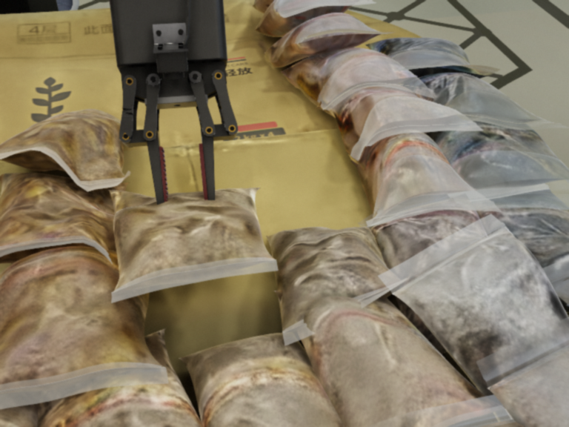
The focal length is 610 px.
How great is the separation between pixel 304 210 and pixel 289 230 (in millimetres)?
78

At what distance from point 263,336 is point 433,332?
0.137m

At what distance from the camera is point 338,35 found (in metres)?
0.811

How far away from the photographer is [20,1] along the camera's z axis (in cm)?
128.7

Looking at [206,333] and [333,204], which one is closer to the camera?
[206,333]

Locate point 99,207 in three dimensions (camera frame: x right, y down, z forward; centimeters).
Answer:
(-18.4, -0.6, 60.9)

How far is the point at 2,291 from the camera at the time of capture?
484mm

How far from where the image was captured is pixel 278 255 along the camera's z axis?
0.567 meters

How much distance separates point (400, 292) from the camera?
0.495 m

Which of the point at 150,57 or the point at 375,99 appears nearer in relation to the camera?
the point at 150,57

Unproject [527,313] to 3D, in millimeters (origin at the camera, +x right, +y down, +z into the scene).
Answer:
(188, 78, 475)

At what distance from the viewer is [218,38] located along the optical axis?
51.7 centimetres

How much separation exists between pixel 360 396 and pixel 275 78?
22.05 inches

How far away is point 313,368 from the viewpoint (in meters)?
0.473

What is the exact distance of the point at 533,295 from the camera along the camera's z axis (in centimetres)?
48.7

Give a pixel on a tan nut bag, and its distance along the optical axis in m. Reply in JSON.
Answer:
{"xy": [71, 144], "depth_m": 0.625}

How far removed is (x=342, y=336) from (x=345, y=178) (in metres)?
0.278

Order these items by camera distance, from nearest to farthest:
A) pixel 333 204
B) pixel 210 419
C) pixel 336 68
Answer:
pixel 210 419, pixel 333 204, pixel 336 68
